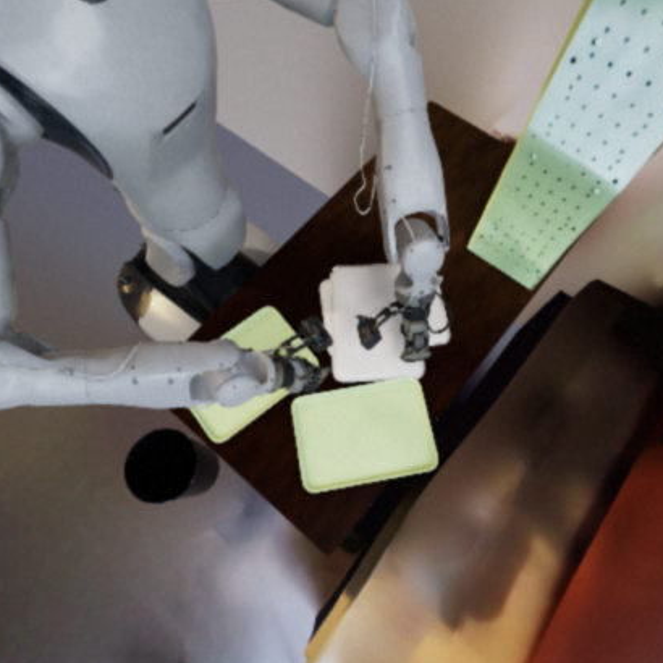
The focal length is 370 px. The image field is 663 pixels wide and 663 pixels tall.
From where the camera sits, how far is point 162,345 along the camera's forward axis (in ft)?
1.938

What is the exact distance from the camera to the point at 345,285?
37.22 inches

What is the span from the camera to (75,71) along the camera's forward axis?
20.00 inches

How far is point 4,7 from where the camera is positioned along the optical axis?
0.473 m

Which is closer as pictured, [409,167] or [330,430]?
[409,167]

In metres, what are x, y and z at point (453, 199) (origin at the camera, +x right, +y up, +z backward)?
(0.346, 0.346, -1.077)

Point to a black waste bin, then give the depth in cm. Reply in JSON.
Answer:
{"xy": [168, 451], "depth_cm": 152.4}

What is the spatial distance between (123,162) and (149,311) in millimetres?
911

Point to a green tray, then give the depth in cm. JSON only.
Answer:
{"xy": [363, 424], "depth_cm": 82.9}

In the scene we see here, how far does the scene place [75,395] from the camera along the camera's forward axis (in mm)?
548

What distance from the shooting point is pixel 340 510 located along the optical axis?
75.9 cm

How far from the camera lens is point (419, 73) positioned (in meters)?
0.595

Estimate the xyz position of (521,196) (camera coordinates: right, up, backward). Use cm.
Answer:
(39.6, 26.5, -79.6)

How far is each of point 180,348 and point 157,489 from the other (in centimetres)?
109.6

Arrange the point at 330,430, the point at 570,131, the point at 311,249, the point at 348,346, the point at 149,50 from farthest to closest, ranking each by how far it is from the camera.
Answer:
the point at 311,249 > the point at 348,346 > the point at 330,430 > the point at 570,131 > the point at 149,50

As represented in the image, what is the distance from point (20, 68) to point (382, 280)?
0.685m

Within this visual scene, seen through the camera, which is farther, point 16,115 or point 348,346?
point 348,346

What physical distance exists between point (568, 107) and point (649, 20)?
0.131 m

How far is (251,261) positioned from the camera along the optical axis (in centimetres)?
149.3
